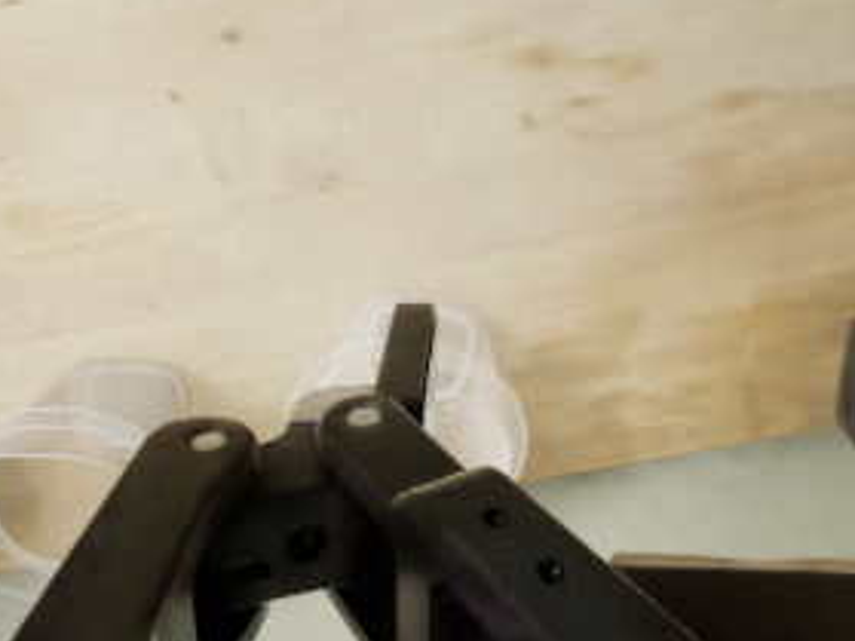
With the gripper as reference, the surface at (274, 213) sits to the left.
The approach-axis offset between the TCP and the surface at (274, 213) is 12.7 centimetres.
